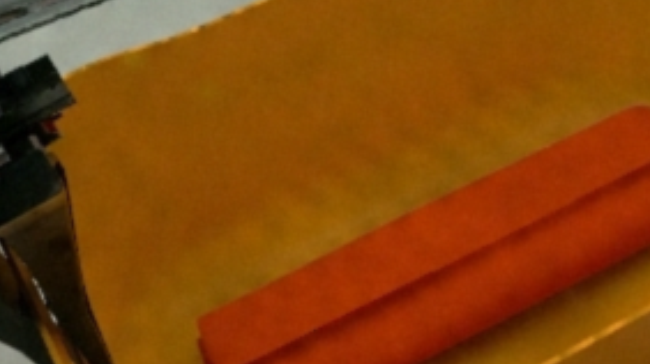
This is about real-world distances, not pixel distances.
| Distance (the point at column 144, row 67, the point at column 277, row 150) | 7.7 centimeters |
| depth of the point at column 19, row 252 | 37.6 centimeters |
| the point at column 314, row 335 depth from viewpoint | 49.8 centimeters |
